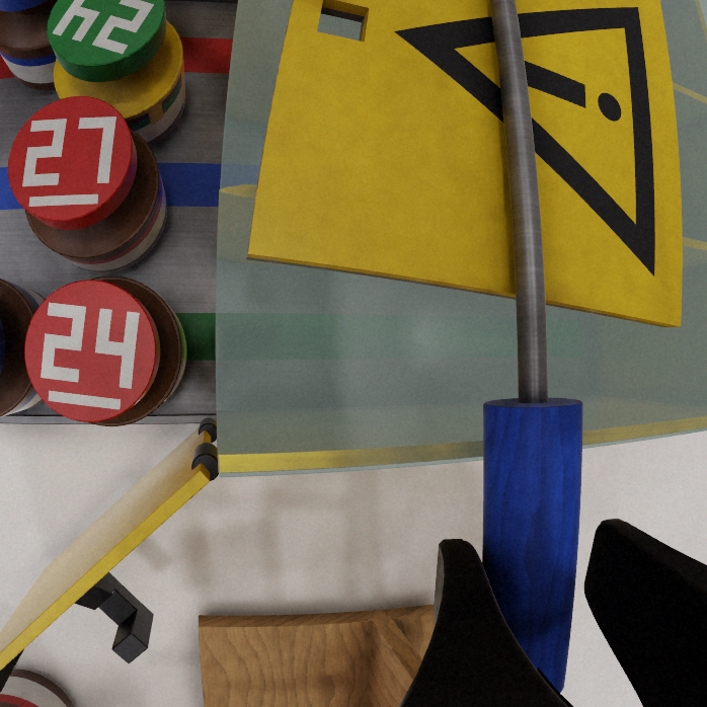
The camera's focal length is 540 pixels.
What's the spacing between the jaw tips and the red-topped cylinder located at <103, 184> in cm?
=> 13 centimeters
Quick one: gripper-relative move to pixel <273, 659>, all three components in cm?
=> left 7 centimeters, down 8 centimeters and forward 5 centimeters
Side offset from my fingertips to pixel <389, 519> in cm?
=> left 3 centimeters
Pixel <389, 519>: still ahead of the fingertips after they advance 5.5 centimeters in the direction they face?
=> yes
